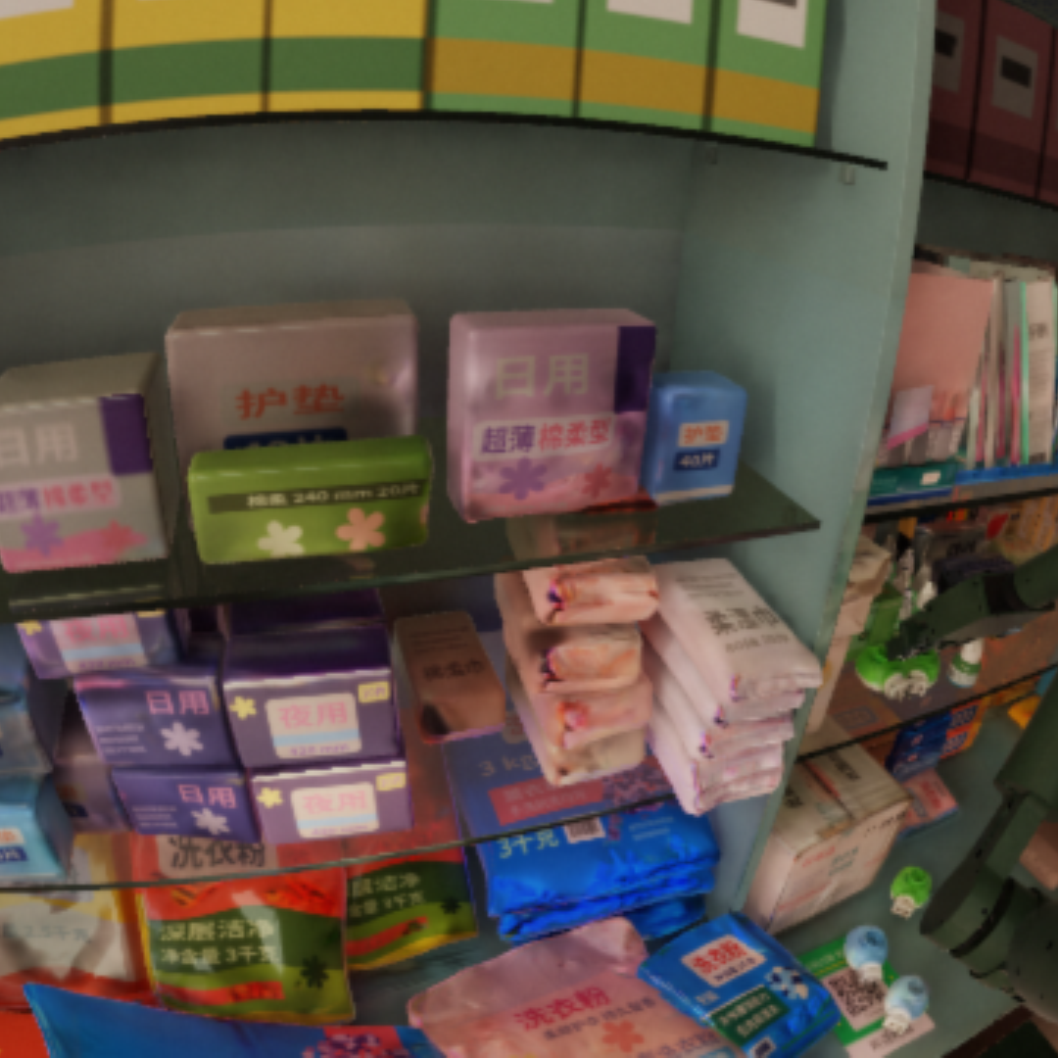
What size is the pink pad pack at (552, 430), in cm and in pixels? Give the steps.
Physical size ≈ 15.6 cm
Endpoints: (552, 309), (552, 510)
Apparent size = 510 − 309 = 201 px
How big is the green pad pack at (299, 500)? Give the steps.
Physical size ≈ 16.7 cm
Endpoints: (191, 509), (431, 490)
Apparent size = √((431 − 191)² + (509 − 490)²) = 241 px
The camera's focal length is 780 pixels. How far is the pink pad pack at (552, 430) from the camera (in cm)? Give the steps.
Distance = focal length × physical size / apparent size = 780 × 15.6 / 201 = 60.5 cm
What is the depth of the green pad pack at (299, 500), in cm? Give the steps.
Distance = focal length × physical size / apparent size = 780 × 16.7 / 241 = 54.0 cm
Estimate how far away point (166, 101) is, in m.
0.388
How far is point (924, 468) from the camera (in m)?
0.666
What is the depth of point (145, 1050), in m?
0.500
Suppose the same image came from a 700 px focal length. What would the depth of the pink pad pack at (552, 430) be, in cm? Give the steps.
Distance = focal length × physical size / apparent size = 700 × 15.6 / 201 = 54.3 cm
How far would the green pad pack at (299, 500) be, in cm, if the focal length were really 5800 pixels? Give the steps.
Distance = focal length × physical size / apparent size = 5800 × 16.7 / 241 = 401.9 cm
